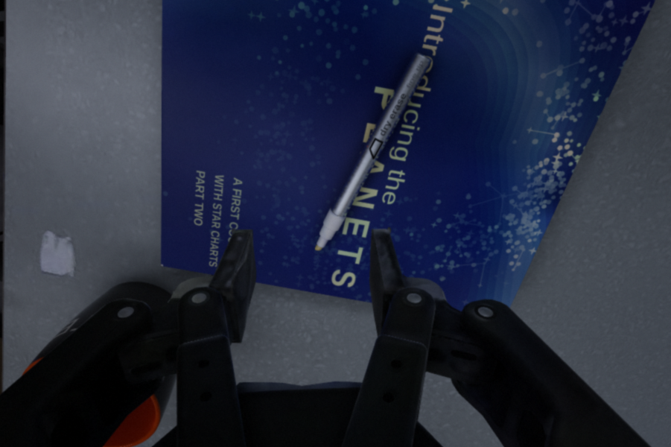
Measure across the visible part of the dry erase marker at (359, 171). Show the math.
Physical span ≈ 12.5 cm
Edge pixels: (316, 250), (423, 55)
Span in the image = √((423 - 316)² + (250 - 55)²) = 222 px
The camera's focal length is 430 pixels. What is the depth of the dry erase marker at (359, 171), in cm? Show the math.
Depth = focal length · physical span / span in the image = 430 · 12.5 / 222 = 24.2 cm
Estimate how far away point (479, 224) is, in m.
0.26
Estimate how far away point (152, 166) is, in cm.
29.0
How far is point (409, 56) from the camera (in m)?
0.22
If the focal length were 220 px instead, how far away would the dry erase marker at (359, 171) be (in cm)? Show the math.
Depth = focal length · physical span / span in the image = 220 · 12.5 / 222 = 12.4 cm
